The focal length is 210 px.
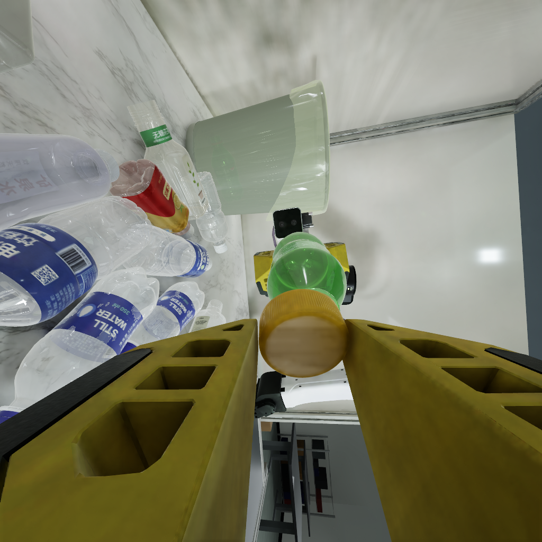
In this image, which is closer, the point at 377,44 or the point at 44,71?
the point at 44,71

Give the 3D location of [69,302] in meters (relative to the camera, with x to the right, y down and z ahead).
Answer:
(-0.148, 0.023, 0.156)

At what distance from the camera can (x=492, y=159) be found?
720mm

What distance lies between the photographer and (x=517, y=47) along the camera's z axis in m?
0.497

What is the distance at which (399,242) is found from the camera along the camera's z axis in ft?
2.543

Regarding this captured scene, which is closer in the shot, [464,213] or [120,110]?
[120,110]

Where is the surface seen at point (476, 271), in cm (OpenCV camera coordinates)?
(71.5, 0.1, 73.9)

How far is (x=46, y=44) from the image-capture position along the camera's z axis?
0.203 metres

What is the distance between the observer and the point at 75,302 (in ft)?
0.688

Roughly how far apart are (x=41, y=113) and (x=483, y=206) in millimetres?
1085

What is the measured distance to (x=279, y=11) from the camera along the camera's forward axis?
386mm

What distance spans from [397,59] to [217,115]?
0.477m

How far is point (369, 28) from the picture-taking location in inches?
16.82

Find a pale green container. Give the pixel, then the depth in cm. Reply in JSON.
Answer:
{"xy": [306, 183], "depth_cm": 42.0}

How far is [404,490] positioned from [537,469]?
0.031 m

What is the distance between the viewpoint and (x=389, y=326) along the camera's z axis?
61 millimetres

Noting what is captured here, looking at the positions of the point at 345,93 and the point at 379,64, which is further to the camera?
the point at 345,93

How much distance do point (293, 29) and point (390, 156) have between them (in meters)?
0.530
